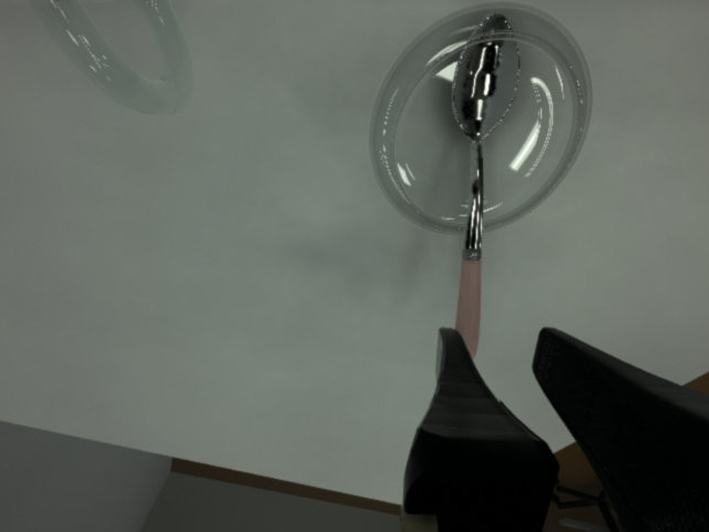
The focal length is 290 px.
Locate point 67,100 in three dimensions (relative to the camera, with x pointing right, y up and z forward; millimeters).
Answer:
(-128, 74, 140)

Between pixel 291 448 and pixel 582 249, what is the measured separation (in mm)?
331

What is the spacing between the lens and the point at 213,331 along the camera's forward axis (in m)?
0.224

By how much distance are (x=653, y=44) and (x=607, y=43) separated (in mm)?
18

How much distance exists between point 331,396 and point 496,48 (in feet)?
0.859

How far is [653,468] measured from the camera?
0.066 metres

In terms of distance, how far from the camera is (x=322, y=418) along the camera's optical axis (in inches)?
11.25

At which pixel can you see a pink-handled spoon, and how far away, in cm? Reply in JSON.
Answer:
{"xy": [474, 105], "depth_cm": 12.1}

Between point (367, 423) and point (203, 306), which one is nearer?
point (203, 306)

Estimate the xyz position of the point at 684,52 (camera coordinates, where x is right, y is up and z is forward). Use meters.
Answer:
(0.131, 0.084, 0.109)

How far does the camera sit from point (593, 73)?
116 mm

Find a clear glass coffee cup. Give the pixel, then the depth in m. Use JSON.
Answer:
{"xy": [91, 57], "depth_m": 0.072}

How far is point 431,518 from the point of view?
0.049 meters

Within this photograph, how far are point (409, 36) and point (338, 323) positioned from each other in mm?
165

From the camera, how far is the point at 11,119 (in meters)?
0.148

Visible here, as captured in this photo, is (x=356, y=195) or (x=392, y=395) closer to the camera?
(x=356, y=195)

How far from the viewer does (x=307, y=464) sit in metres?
0.348

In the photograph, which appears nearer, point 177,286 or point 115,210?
point 115,210

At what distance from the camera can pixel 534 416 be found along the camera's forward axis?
26.1 cm
